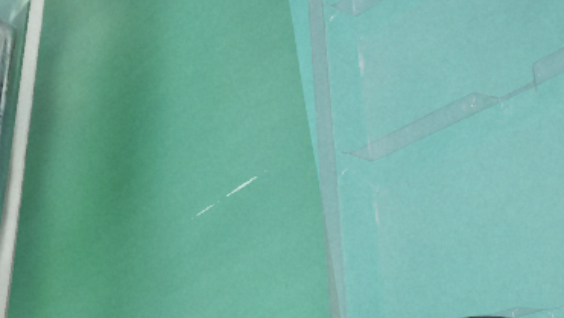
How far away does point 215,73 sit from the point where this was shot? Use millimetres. Around 513 millimetres.
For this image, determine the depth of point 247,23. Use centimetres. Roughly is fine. Around 51 centimetres.
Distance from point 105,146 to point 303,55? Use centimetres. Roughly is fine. Around 21 centimetres.
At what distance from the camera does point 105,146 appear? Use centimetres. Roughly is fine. Around 58 centimetres.
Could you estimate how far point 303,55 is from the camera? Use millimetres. Around 443 millimetres.
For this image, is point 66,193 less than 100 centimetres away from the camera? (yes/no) Yes.
